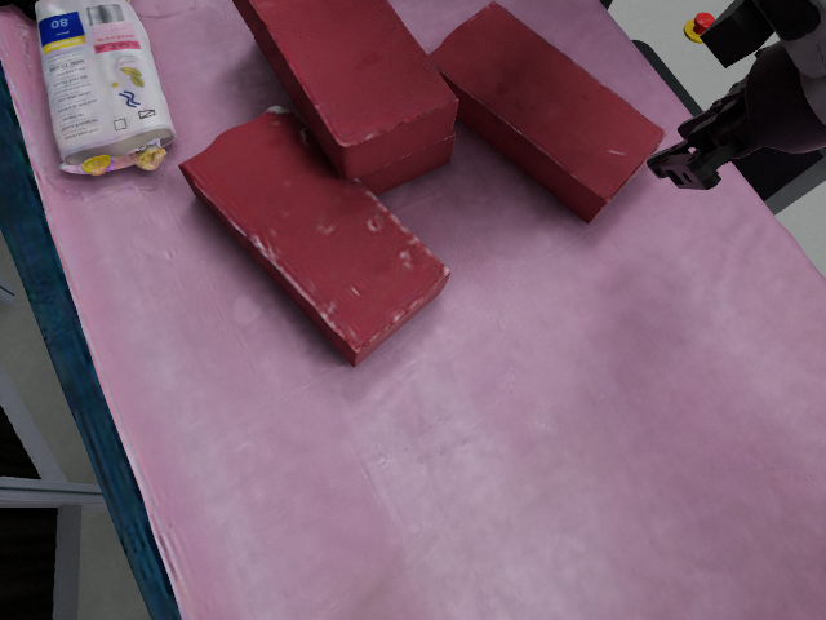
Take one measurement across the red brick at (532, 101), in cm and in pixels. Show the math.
Actual span ~ 24.1 cm
Endpoints: (449, 34), (629, 180)
Span in pixels = sqrt((629 - 449)**2 + (180 - 34)**2) = 232 px
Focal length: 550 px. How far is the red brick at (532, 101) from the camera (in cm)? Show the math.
Distance = focal length * actual span / span in pixels = 550 * 24.1 / 232 = 57.1 cm
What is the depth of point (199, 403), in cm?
48.4
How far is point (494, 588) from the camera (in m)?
0.458
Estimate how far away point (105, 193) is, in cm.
54.0
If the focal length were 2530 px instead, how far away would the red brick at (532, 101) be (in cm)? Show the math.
Distance = focal length * actual span / span in pixels = 2530 * 24.1 / 232 = 262.8 cm
